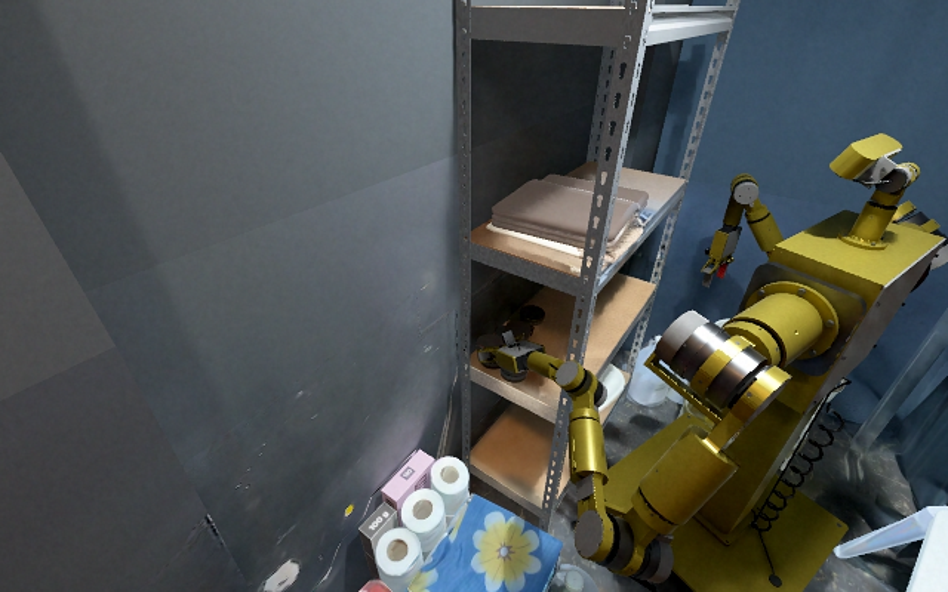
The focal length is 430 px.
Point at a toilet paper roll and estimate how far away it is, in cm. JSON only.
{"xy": [399, 570], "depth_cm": 96.5}
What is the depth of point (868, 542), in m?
1.29
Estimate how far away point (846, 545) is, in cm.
137.1
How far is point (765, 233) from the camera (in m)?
1.30
